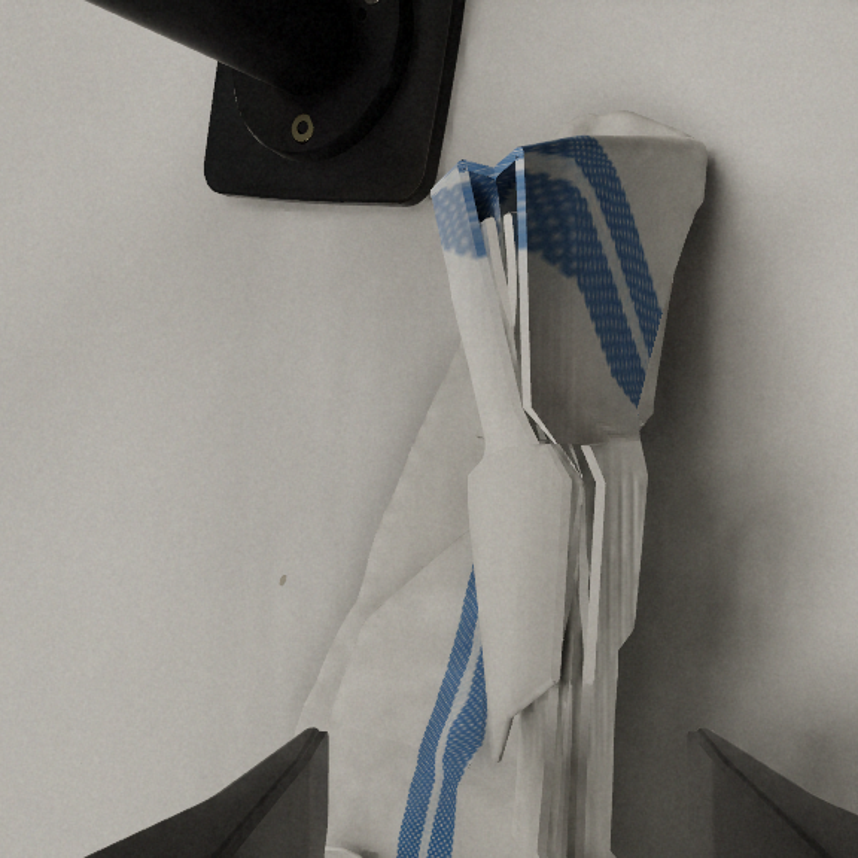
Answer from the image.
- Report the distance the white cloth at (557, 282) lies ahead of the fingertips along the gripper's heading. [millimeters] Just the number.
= 23
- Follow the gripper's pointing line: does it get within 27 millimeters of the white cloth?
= No
